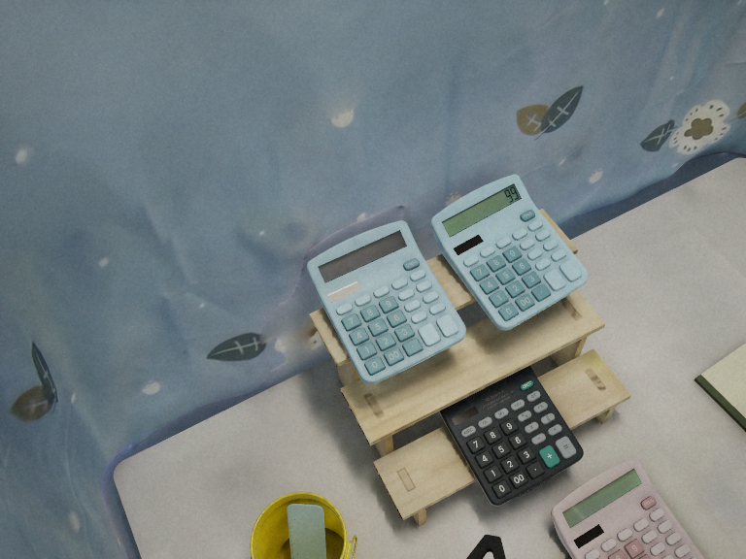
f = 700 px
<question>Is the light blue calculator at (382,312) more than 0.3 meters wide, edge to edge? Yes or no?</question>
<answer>no</answer>
